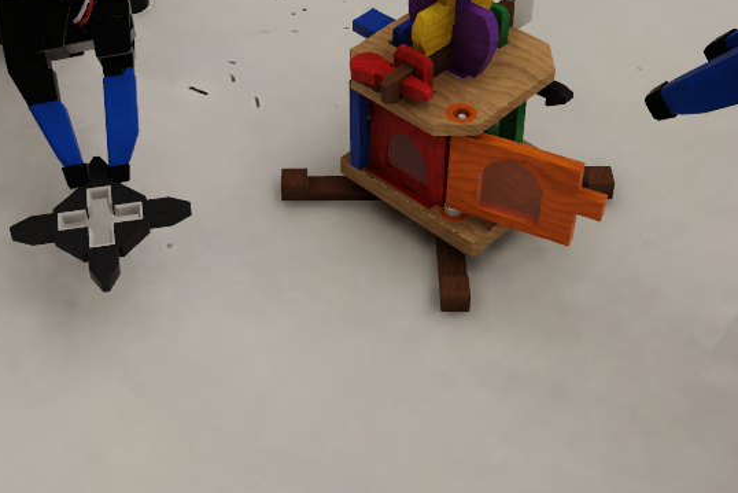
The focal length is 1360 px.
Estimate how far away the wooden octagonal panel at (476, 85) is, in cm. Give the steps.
Physical span: about 8.7 cm
Opposite edges: (393, 112), (554, 61)
Span in the image = sqrt((554 - 393)^2 + (112 - 61)^2) = 169 px
Depth = focal length * physical span / span in the image = 1360 * 8.7 / 169 = 70.0 cm
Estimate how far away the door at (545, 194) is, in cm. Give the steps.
Physical span: about 7.7 cm
Opposite edges: (448, 168), (604, 210)
Span in the image = sqrt((604 - 448)^2 + (210 - 168)^2) = 162 px
Depth = focal length * physical span / span in the image = 1360 * 7.7 / 162 = 64.6 cm
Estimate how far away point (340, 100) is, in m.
0.802
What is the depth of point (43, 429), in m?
0.628
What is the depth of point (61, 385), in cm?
64.7
